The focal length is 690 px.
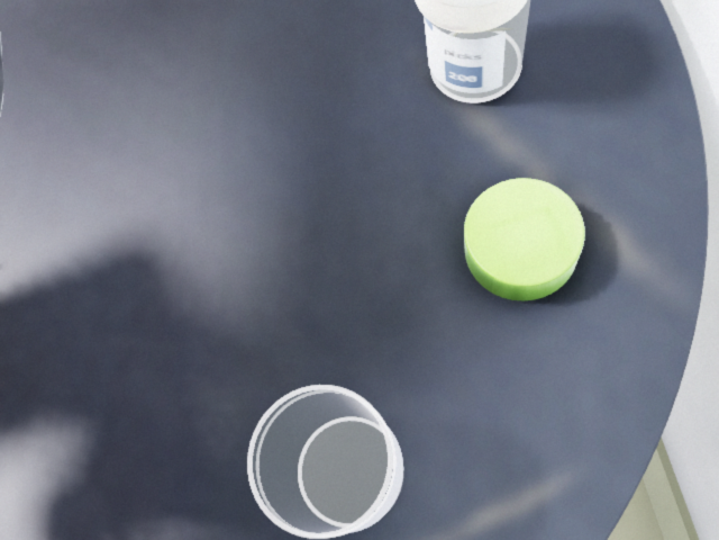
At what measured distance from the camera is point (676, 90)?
0.323m

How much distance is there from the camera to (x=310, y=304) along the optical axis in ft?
1.035

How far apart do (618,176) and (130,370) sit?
0.790 ft

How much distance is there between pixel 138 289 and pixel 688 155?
263mm

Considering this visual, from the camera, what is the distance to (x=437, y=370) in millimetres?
296

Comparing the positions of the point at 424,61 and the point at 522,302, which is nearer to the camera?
the point at 522,302

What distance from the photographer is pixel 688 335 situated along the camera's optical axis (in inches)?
11.22

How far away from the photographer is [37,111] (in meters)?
0.378

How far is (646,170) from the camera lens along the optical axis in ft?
1.024

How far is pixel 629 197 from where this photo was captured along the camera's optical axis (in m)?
0.309

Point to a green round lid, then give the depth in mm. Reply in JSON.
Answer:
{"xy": [517, 241], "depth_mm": 286}

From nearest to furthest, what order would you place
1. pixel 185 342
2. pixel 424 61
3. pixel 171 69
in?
pixel 185 342 < pixel 424 61 < pixel 171 69

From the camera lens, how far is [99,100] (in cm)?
37.4

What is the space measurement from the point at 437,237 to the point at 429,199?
0.065 feet

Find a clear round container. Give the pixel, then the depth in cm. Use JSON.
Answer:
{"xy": [321, 484], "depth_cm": 28.6}

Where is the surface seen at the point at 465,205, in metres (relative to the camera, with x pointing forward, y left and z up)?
(0.320, -0.049, 0.030)

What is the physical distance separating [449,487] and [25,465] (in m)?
0.190

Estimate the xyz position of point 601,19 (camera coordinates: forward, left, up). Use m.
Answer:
(0.342, -0.120, 0.124)

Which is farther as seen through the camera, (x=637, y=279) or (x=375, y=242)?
(x=375, y=242)
